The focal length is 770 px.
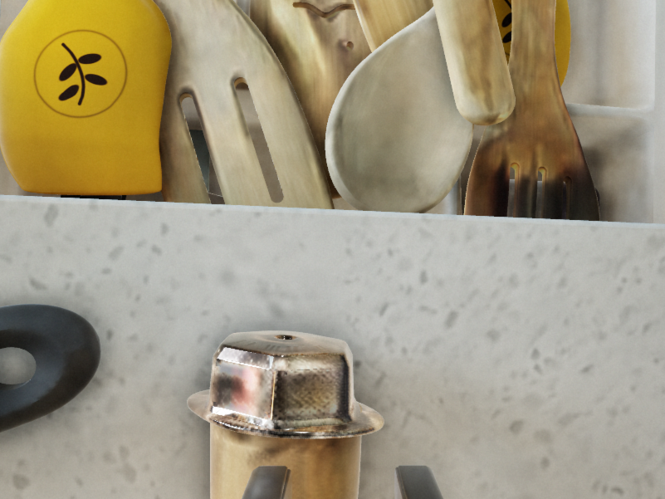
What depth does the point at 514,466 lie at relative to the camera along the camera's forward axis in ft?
0.68

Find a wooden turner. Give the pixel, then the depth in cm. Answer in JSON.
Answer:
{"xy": [460, 2], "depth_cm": 29.8}

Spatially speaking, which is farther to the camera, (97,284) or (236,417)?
(97,284)

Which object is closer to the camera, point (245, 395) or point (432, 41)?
point (245, 395)

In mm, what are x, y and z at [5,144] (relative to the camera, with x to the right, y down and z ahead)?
(-119, -38, 279)

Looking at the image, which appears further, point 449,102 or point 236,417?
point 449,102

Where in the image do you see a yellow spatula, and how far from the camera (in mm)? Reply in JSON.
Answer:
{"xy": [56, 83], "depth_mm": 282}

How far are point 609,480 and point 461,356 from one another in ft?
0.18

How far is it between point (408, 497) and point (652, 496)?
119 mm

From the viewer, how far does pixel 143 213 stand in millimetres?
190

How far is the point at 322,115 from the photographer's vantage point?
0.997 ft

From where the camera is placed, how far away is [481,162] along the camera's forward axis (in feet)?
1.02

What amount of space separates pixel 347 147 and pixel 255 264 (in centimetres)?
9.6

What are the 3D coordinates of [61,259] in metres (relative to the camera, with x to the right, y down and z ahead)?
(-0.066, 0.002, 0.186)

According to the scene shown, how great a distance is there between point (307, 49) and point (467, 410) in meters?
0.17

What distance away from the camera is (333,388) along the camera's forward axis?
0.531 feet

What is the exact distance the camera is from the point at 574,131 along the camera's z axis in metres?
0.32

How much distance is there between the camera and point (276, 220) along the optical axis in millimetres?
196

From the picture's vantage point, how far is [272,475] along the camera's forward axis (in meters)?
0.14
